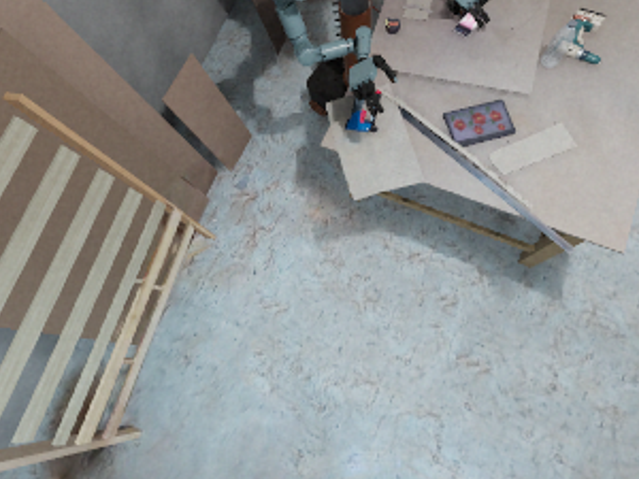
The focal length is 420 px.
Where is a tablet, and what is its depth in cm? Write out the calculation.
Location: (490, 124)
Endpoints: (449, 131), (508, 116)
Size in the image = √((508 - 449)² + (131 - 116)²) = 61 px
Actual size ≈ 24.3 cm
Depth = focal length · actual size / size in the image = 420 · 24.3 / 61 = 167.3 cm
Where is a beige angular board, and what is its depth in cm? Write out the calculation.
Location: (365, 177)
Endpoints: (338, 154), (406, 132)
Size in the image = √((406 - 338)² + (154 - 132)²) = 71 px
Actual size ≈ 30.2 cm
Depth = focal length · actual size / size in the image = 420 · 30.2 / 71 = 178.6 cm
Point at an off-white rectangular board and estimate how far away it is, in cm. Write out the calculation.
Location: (522, 158)
Endpoints: (493, 165), (568, 133)
Size in the image = √((568 - 493)² + (165 - 133)²) = 82 px
Actual size ≈ 31.9 cm
Depth = focal length · actual size / size in the image = 420 · 31.9 / 82 = 163.4 cm
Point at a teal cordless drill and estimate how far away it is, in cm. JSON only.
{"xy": [578, 52], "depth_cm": 172.5}
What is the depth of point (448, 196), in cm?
247.8
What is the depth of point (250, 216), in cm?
265.6
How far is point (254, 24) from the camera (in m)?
3.172
